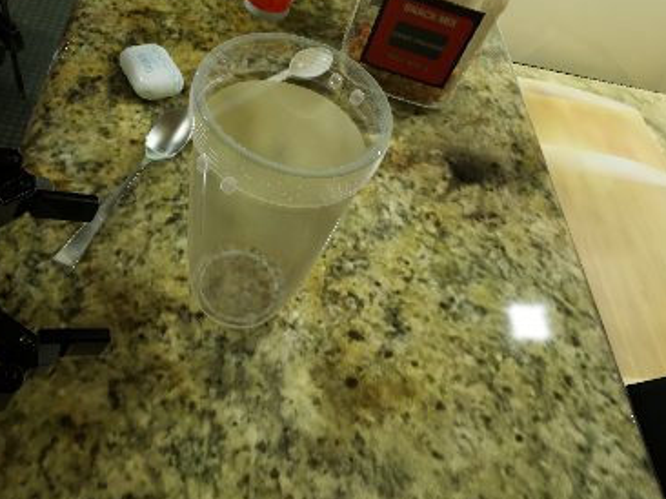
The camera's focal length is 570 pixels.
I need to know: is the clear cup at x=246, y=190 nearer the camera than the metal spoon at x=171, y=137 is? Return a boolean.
True
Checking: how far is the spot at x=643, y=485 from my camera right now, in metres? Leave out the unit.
0.433
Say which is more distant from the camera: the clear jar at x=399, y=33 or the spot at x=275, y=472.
clear jar at x=399, y=33
